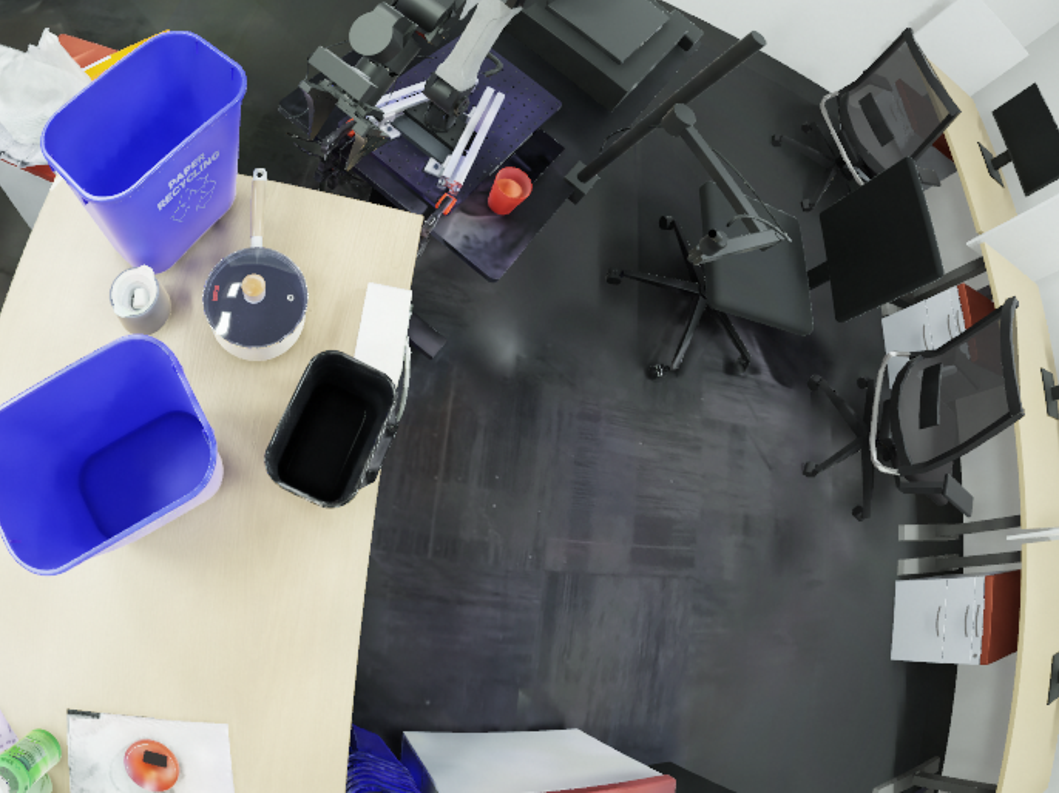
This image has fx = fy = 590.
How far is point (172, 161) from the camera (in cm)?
66.7
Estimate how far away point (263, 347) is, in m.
0.838
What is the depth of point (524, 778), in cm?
111.8
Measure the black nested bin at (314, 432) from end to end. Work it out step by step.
True span ≈ 19.3 cm
Edge pixels: (303, 498), (370, 365)
Span in the image = √((370 − 303)² + (498 − 365)²) = 149 px
